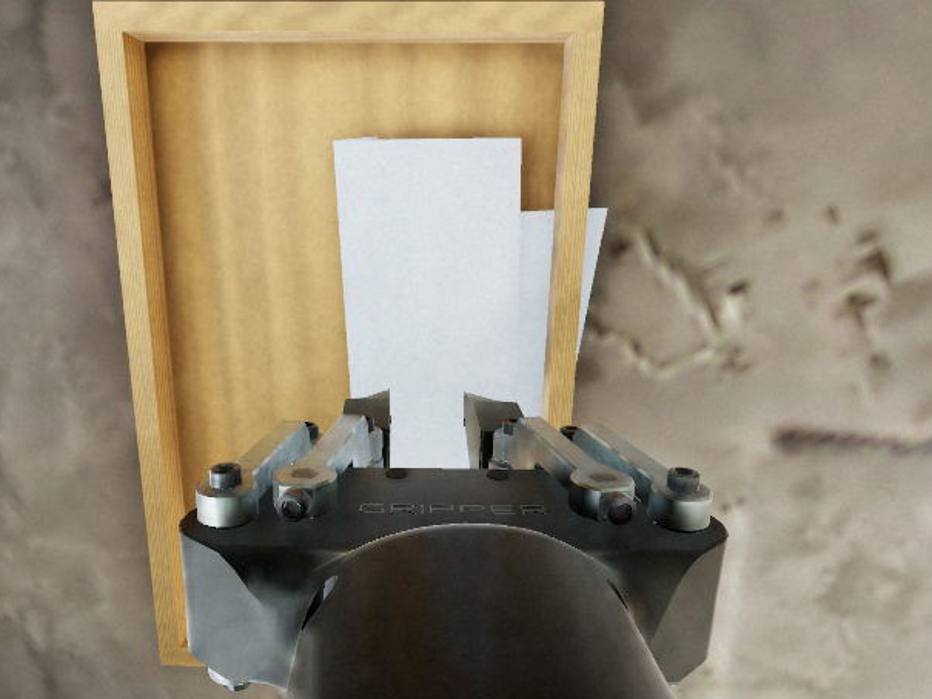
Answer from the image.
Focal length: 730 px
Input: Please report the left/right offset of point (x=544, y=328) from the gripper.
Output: Right: 1.7 in
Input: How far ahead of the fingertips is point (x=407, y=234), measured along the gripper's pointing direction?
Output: ~0.7 in
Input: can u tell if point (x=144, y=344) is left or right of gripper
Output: Left
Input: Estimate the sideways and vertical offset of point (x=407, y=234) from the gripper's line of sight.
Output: Left: 0.2 in, up: 2.0 in
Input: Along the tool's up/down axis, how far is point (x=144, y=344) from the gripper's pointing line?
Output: Up: 0.6 in
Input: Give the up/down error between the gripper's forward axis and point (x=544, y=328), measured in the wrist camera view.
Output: Up: 0.8 in
